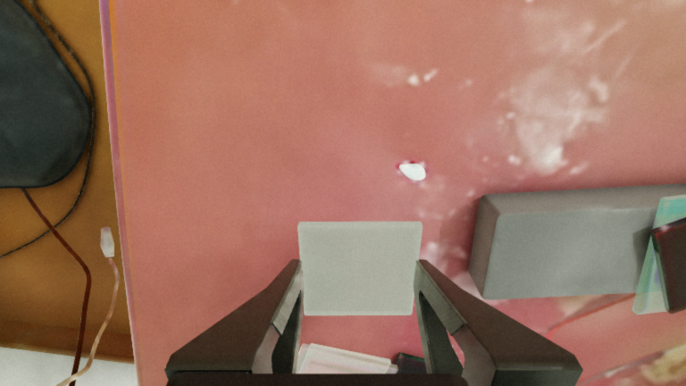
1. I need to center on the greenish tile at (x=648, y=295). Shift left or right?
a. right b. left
a
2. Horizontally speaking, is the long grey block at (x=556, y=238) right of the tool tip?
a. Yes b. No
a
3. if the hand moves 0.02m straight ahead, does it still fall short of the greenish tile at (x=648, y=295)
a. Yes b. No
b
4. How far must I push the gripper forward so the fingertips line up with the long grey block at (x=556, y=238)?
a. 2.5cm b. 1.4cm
b
